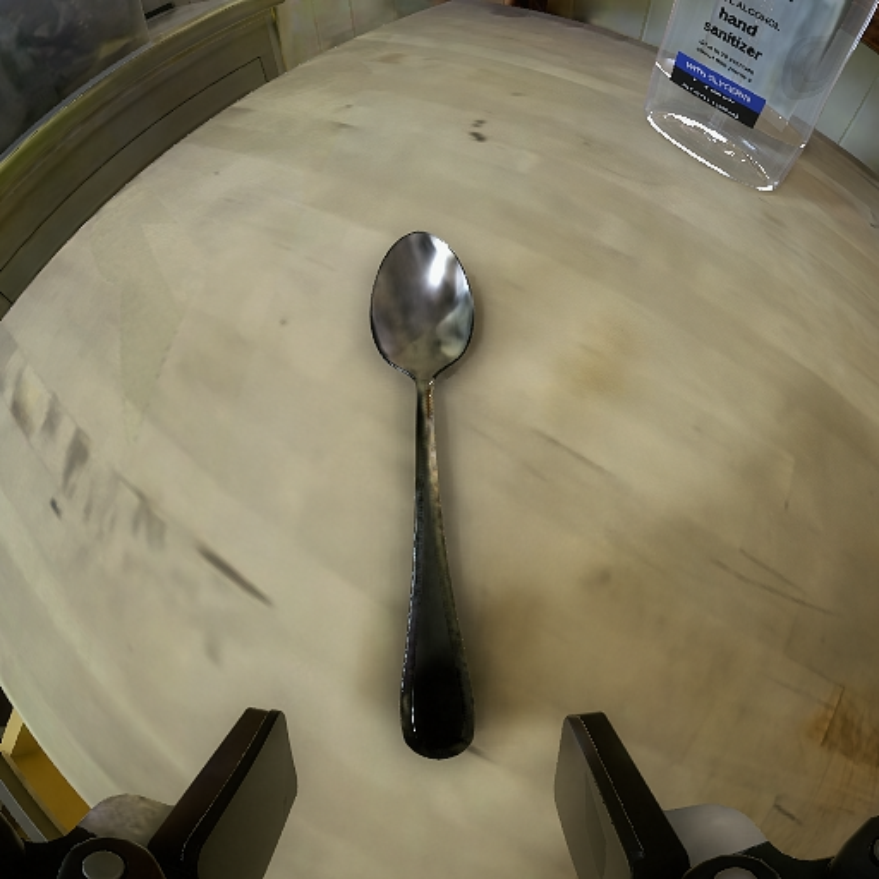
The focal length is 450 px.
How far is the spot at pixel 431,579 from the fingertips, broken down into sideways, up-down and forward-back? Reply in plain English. Approximately 1 mm right, 20 mm up and 46 mm forward.
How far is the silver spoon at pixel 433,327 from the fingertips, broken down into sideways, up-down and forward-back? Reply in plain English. Approximately 1 mm right, 95 mm up and 84 mm forward.
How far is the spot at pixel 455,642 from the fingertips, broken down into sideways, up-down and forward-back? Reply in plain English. Approximately 7 mm right, 4 mm up and 41 mm forward.
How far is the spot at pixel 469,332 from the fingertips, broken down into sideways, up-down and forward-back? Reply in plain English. Approximately 13 mm right, 92 mm up and 77 mm forward.
